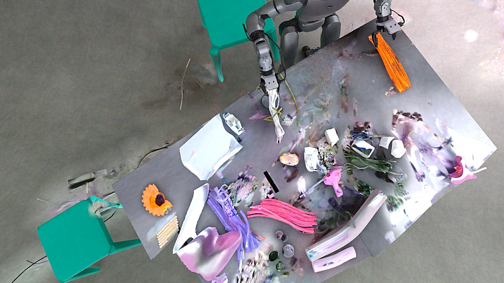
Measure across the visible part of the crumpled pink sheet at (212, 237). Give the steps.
Real size ~ 26.2 cm
Edges: (181, 226), (237, 247)
Apparent size = sqrt((237 - 181)**2 + (247 - 226)**2) = 60 px
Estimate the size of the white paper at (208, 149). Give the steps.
Real size ~ 24.8 cm
Edges: (188, 168), (228, 132)
Apparent size = sqrt((228 - 188)**2 + (168 - 132)**2) = 54 px
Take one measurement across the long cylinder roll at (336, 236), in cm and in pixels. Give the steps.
Real size ~ 41.9 cm
Edges: (310, 261), (384, 193)
Apparent size = sqrt((384 - 310)**2 + (261 - 193)**2) = 100 px
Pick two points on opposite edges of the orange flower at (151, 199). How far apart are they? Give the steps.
Real size ~ 13.7 cm
Edges: (144, 190), (164, 213)
Apparent size = sqrt((164 - 144)**2 + (213 - 190)**2) = 30 px
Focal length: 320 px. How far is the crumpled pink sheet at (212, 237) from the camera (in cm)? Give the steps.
Depth = focal length * real size / apparent size = 320 * 26.2 / 60 = 139.7 cm
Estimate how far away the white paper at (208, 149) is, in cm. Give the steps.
Depth = focal length * real size / apparent size = 320 * 24.8 / 54 = 147.0 cm
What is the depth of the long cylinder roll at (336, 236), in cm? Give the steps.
Depth = focal length * real size / apparent size = 320 * 41.9 / 100 = 134.1 cm
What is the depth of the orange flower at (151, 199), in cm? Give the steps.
Depth = focal length * real size / apparent size = 320 * 13.7 / 30 = 146.1 cm
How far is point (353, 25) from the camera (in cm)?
237.9
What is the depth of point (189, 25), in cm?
247.7
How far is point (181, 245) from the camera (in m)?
1.39
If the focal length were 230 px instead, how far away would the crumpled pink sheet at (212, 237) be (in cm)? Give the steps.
Depth = focal length * real size / apparent size = 230 * 26.2 / 60 = 100.4 cm
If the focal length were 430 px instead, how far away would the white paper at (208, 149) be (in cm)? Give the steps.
Depth = focal length * real size / apparent size = 430 * 24.8 / 54 = 197.5 cm
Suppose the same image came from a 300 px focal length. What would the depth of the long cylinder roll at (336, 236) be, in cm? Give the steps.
Depth = focal length * real size / apparent size = 300 * 41.9 / 100 = 125.7 cm
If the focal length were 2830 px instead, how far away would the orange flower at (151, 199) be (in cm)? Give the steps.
Depth = focal length * real size / apparent size = 2830 * 13.7 / 30 = 1292.4 cm
